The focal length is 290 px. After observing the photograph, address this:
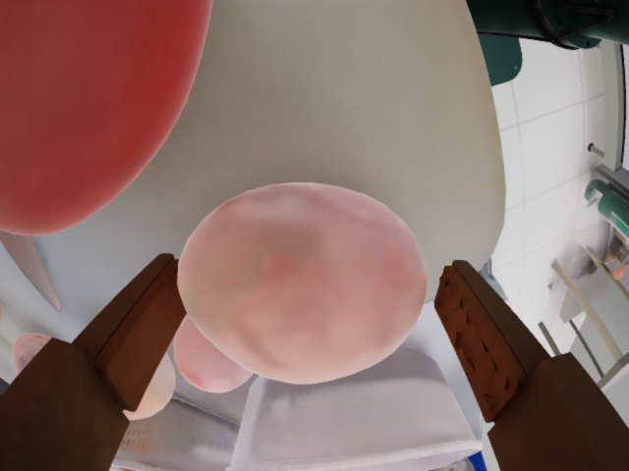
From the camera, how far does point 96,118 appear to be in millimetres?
24

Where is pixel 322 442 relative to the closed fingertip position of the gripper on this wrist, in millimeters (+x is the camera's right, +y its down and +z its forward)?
(5, 90, 53)

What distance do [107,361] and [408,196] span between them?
81mm

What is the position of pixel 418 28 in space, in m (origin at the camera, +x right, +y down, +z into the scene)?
(0.024, -0.048, 0.053)

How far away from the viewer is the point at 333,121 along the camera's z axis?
6.7cm

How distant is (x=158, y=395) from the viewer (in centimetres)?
9.6

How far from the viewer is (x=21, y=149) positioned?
19 mm

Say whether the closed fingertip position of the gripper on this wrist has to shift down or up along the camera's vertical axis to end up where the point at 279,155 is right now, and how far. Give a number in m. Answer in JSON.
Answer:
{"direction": "up", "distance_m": 0.032}

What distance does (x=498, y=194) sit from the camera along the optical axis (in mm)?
82

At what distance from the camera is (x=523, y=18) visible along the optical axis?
22.1cm

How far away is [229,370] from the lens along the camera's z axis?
83 mm

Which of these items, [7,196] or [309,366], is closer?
[7,196]

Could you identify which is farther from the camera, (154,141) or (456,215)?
(456,215)

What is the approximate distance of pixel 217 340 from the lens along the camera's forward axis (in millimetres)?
47

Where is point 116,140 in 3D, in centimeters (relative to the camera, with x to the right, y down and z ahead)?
(-2.4, -1.2, 2.9)

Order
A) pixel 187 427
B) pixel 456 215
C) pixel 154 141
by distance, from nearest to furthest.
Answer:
1. pixel 154 141
2. pixel 456 215
3. pixel 187 427

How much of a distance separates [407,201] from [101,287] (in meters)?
0.12

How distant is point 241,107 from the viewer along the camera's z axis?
0.06 meters

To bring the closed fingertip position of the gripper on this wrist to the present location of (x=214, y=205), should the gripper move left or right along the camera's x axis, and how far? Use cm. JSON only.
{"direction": "left", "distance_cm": 2.8}

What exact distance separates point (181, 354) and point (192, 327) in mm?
11

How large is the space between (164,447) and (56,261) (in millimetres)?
182

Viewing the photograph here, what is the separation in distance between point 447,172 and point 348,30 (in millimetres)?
47

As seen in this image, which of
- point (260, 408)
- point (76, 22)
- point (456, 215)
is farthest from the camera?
point (260, 408)

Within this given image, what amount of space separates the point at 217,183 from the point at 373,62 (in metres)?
0.05

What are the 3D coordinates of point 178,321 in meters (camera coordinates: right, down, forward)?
(-0.031, 0.019, 0.059)

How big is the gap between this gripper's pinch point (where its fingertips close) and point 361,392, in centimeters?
10.9

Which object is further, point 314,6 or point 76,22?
point 314,6
